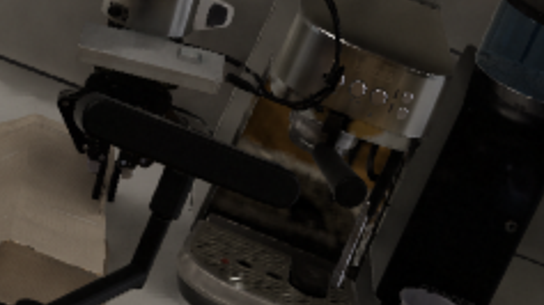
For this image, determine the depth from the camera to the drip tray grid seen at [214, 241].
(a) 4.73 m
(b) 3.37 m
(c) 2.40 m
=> c
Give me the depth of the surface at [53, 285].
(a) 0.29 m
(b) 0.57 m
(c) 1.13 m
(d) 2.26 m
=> d
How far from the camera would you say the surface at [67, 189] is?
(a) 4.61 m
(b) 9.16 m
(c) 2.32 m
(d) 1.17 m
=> c
